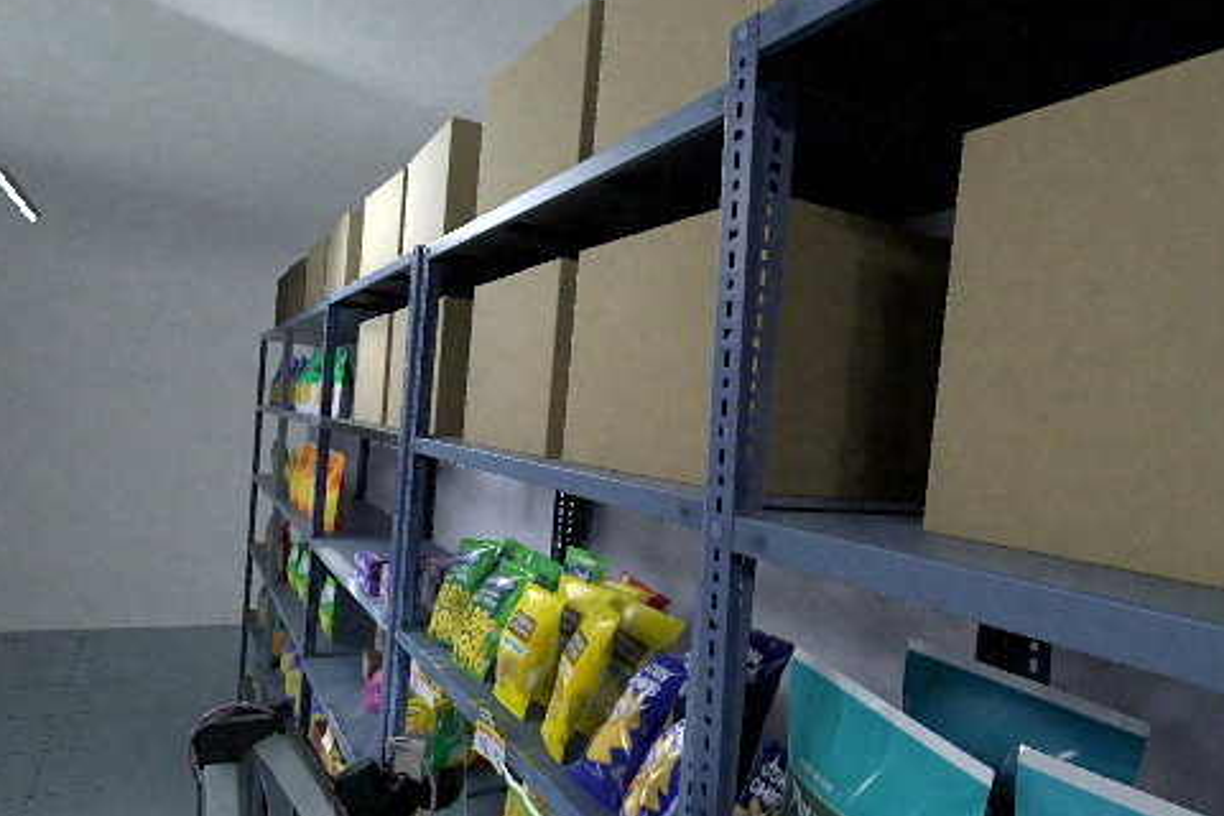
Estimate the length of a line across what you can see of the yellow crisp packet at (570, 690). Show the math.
Actual span ≈ 20.7 cm
Endpoints: (545, 741), (611, 609)
Span in the image = √((611 - 545)² + (741 - 609)²) = 148 px
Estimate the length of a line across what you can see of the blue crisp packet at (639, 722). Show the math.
Actual span ≈ 19.7 cm
Endpoints: (589, 794), (686, 657)
Span in the image = √((686 - 589)² + (794 - 657)²) = 168 px
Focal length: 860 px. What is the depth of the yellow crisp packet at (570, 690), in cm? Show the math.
Distance = focal length × actual span / span in the image = 860 × 20.7 / 148 = 120.3 cm
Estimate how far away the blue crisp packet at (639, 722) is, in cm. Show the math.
Distance = focal length × actual span / span in the image = 860 × 19.7 / 168 = 100.8 cm
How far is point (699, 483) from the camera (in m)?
0.93
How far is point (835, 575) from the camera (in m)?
0.57
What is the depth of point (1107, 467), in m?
0.53
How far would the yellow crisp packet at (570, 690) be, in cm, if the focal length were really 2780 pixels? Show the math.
Distance = focal length × actual span / span in the image = 2780 × 20.7 / 148 = 388.8 cm
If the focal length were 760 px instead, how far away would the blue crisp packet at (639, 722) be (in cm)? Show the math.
Distance = focal length × actual span / span in the image = 760 × 19.7 / 168 = 89.1 cm
